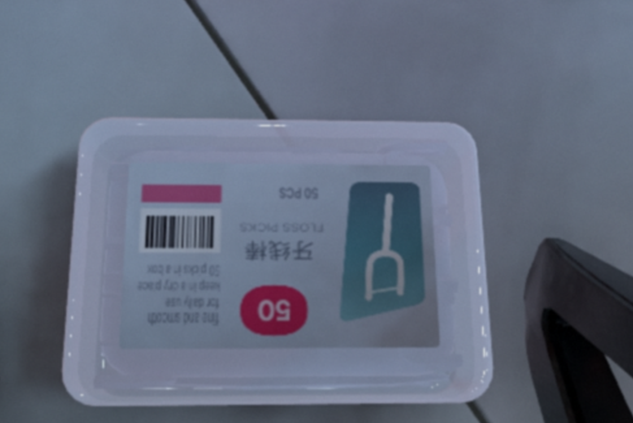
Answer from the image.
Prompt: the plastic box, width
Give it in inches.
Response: 2.2 in

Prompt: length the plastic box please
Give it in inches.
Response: 3.1 in

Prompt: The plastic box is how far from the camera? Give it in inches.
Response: 4.3 in

